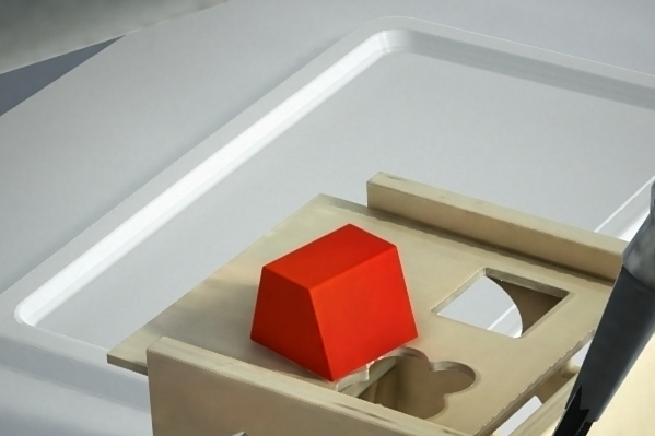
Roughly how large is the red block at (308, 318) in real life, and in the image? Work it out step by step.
Physical size ≈ 5.4 cm
Endpoints: (258, 344), (402, 272)
Size in pixels = √((402 - 258)² + (344 - 272)²) = 161 px
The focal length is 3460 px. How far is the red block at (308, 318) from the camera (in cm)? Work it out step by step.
Depth = focal length · physical size / size in pixels = 3460 · 5.4 / 161 = 116.0 cm
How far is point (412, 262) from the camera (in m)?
1.194
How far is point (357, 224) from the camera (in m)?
1.218
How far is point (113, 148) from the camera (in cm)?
155.4
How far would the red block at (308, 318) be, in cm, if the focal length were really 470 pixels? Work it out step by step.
Depth = focal length · physical size / size in pixels = 470 · 5.4 / 161 = 15.8 cm
